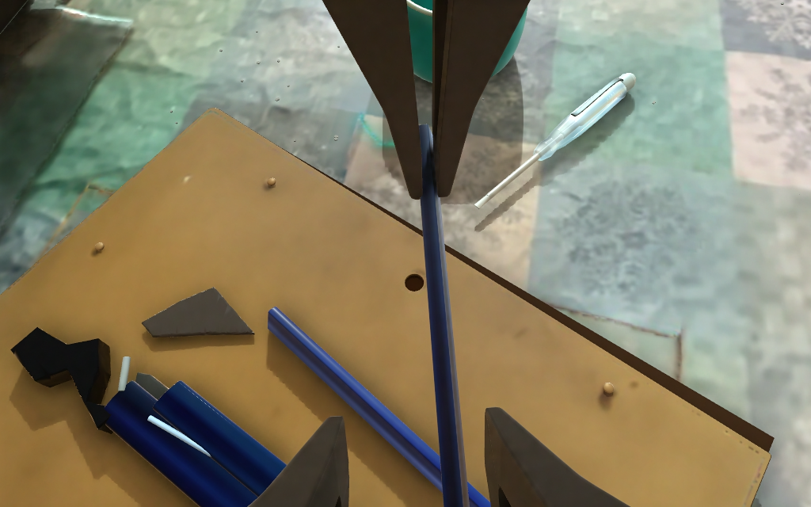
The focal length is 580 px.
In the wrist cam view, is point x=373, y=103 up or down from where the gripper points, and by how much? Use inches. Tell me briefly.
Answer:
1.0 inches up relative to the gripper axis.
Where do I need to move, side to side and up and down, to be pointing at the small screwdriver at x=583, y=118? Use inches. Answer in a sentence.
Answer:
Adjust 3.8 inches right and 0.9 inches up.
What planar move lines the claw up with point x=100, y=1, no forward motion? Use inches. Answer in a sentence.
Answer:
Move 7.4 inches left and 3.1 inches up.
How far am I from the thin blue strip at x=275, y=325, measured at the fingertips? Use inches. Tell me briefly.
Answer:
Looks like 5.1 inches.
Looking down the gripper's axis, how far ahead of the tips is the small screwdriver at x=583, y=118? Use inches. Tell me briefly.
Answer:
8.3 inches in the pointing direction.
